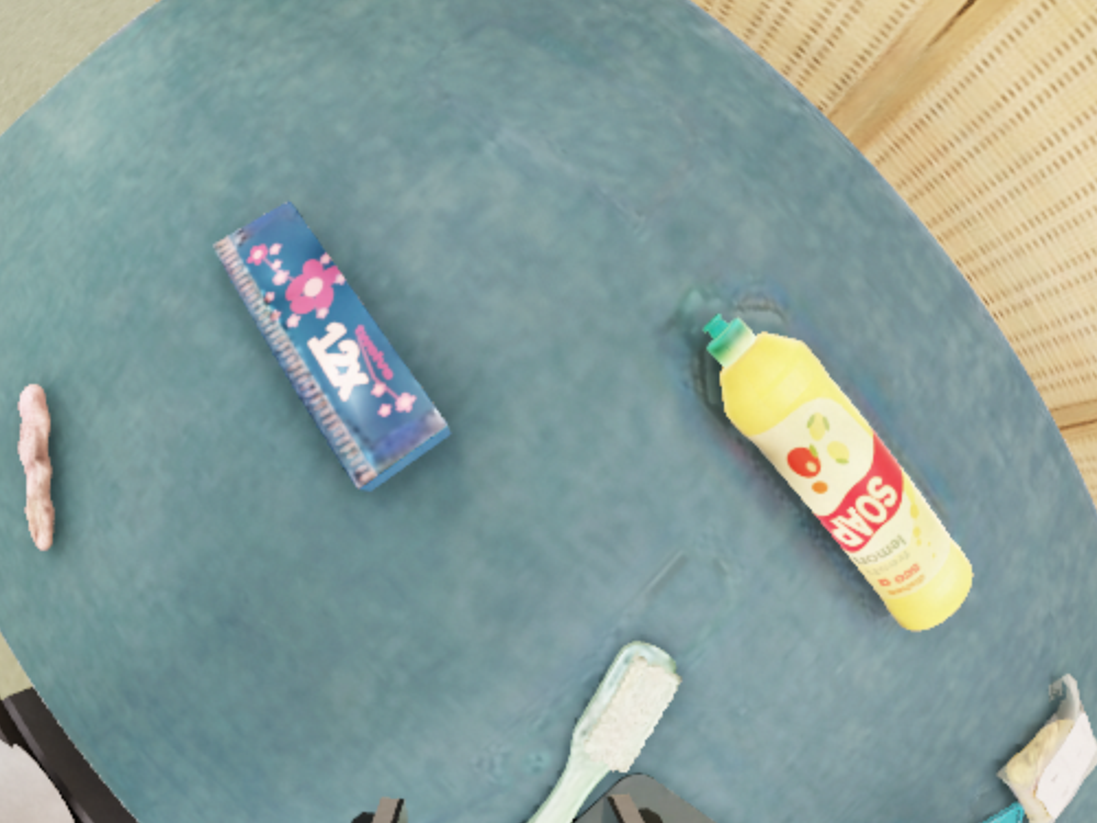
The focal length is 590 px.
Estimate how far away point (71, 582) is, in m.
0.304
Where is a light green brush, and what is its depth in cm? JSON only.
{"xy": [635, 707], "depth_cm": 27.9}
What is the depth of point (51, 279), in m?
0.333
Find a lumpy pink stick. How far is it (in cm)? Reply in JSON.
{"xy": [38, 483], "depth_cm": 29.5}
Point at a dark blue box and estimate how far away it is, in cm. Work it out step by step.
Pixel: (347, 393)
Opposite edges: (285, 372), (368, 314)
Apparent span = √((368 − 285)² + (372 − 314)²) = 101 px
Real span ≈ 5.2 cm
Distance from the camera = focal length × real span / apparent span = 590 × 5.2 / 101 = 30.4 cm
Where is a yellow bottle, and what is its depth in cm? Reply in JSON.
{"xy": [810, 451], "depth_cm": 26.9}
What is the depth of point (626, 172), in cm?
34.5
